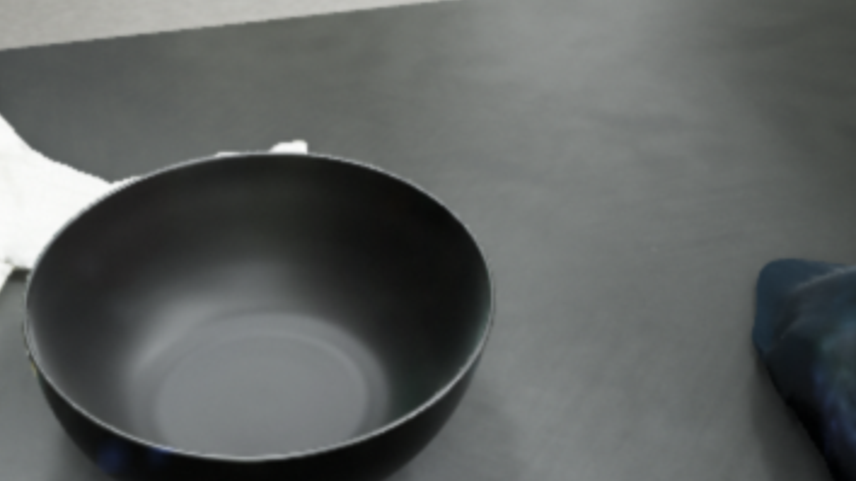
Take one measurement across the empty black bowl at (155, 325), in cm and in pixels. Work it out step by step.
True size ≈ 17.2 cm
Edges: (48, 403), (487, 256)
Size in pixels = √((487 − 48)² + (403 − 256)²) = 463 px
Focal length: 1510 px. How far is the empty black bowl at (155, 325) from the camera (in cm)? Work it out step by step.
Depth = focal length × true size / size in pixels = 1510 × 17.2 / 463 = 56.1 cm
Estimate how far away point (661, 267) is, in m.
0.665
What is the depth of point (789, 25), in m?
0.850
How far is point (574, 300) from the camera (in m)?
0.644
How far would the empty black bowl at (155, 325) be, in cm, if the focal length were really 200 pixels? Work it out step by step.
Depth = focal length × true size / size in pixels = 200 × 17.2 / 463 = 7.4 cm
